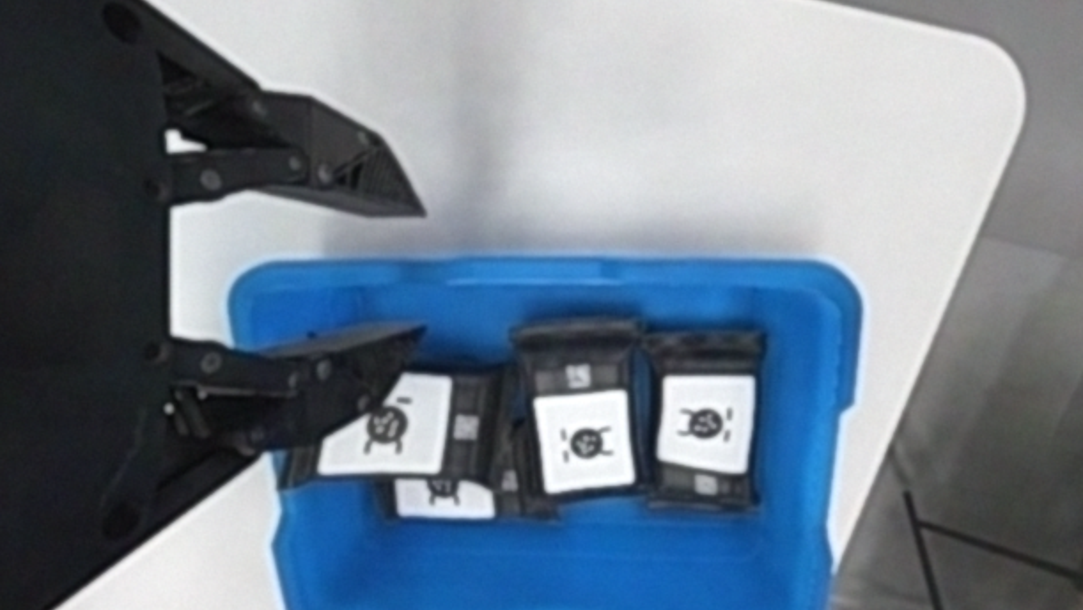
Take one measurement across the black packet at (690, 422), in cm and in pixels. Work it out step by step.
True size ≈ 6.9 cm
Edge pixels: (647, 422), (758, 422)
Apparent size = 758 − 647 = 111 px
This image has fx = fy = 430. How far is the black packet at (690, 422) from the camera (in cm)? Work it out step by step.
Distance from the camera = focal length × true size ÷ apparent size = 430 × 6.9 ÷ 111 = 26.7 cm
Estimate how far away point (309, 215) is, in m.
0.29
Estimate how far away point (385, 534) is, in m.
0.31
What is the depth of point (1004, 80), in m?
0.25
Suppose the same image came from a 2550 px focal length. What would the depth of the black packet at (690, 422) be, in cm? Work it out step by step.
Distance from the camera = focal length × true size ÷ apparent size = 2550 × 6.9 ÷ 111 = 158.5 cm
